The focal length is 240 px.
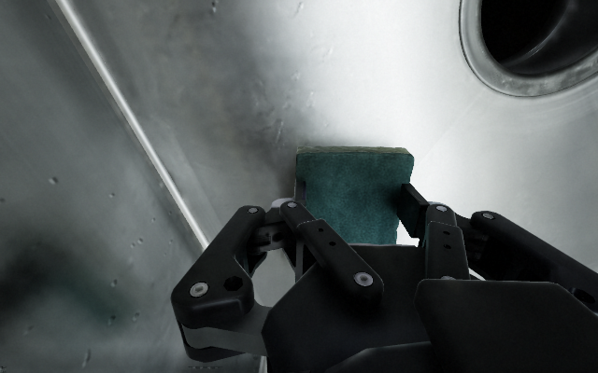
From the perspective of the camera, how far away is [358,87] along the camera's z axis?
0.156 m

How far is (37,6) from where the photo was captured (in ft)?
0.402

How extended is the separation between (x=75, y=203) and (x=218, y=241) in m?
0.081

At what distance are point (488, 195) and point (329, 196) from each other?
0.130 m

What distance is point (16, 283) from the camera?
91 millimetres

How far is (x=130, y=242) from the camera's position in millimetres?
142

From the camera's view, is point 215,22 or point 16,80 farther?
point 215,22

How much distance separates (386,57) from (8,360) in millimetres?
217

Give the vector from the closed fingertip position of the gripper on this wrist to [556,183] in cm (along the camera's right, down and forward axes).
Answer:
(15.8, -0.3, 1.2)

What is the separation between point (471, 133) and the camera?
0.169 m

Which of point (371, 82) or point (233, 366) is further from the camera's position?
point (233, 366)

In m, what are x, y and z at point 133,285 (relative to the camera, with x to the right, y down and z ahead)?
(-0.093, 0.056, 0.137)

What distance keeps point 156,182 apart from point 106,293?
0.076 metres

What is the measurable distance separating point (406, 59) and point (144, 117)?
172mm

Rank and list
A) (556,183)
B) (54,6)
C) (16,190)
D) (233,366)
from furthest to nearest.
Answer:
(233,366)
(556,183)
(54,6)
(16,190)

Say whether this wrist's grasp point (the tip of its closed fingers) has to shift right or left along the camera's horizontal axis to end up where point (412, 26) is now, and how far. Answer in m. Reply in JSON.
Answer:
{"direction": "right", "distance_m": 0.032}

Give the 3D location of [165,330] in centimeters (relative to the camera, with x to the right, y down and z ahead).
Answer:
(-8.2, 8.9, 15.1)

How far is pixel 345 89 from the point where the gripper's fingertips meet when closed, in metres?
0.065

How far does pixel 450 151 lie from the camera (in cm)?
17.5

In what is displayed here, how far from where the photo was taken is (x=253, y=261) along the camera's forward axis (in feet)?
0.382

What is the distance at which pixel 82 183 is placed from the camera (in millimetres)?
123

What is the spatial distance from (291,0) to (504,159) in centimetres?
17.8

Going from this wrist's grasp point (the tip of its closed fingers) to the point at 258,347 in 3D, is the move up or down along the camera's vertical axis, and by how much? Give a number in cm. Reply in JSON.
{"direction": "down", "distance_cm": 4.6}

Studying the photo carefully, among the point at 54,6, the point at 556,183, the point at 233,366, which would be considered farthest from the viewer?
the point at 233,366

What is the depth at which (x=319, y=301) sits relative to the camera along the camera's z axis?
0.073 m

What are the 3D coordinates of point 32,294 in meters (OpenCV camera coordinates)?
(-0.104, 0.042, 0.095)

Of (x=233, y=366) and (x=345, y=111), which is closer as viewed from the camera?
(x=345, y=111)
